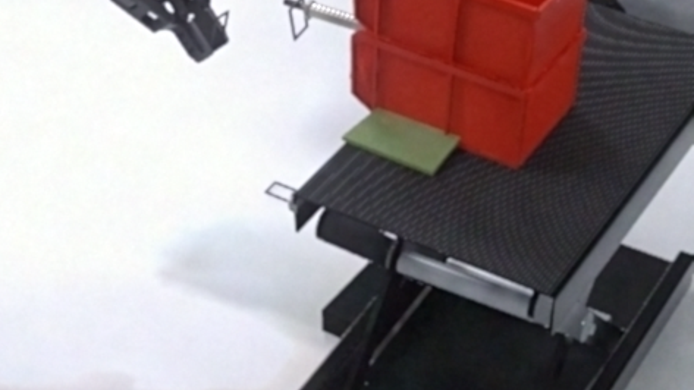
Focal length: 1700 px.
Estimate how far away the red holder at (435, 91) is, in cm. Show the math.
True size ≈ 18.1 cm
Edge pixels: (358, 99), (573, 97)
Apparent size = √((573 - 358)² + (99 - 97)²) = 215 px
Depth = focal length · true size / apparent size = 1700 · 18.1 / 215 = 143.1 cm
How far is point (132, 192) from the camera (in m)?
1.821
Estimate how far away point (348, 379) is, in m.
1.522
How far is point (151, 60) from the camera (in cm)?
200.7
